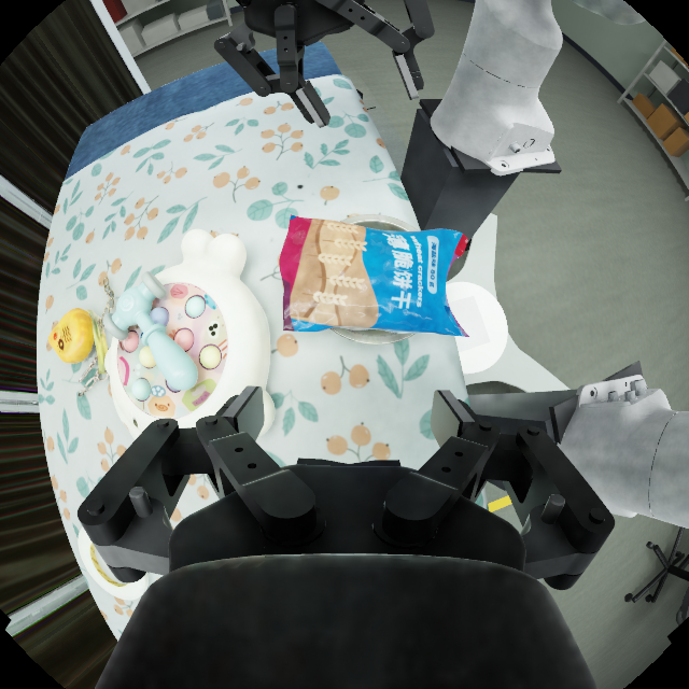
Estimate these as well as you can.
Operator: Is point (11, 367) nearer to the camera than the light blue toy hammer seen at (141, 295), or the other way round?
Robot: the light blue toy hammer seen at (141, 295)
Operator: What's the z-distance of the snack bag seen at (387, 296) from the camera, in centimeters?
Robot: about 24 centimeters
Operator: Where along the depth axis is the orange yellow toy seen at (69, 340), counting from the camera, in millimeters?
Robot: about 286 millimeters
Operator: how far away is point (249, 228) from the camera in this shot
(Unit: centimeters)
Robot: about 34 centimeters
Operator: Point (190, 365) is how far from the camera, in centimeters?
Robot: about 25 centimeters
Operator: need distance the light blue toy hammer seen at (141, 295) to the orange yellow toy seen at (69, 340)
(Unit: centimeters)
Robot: about 17 centimeters
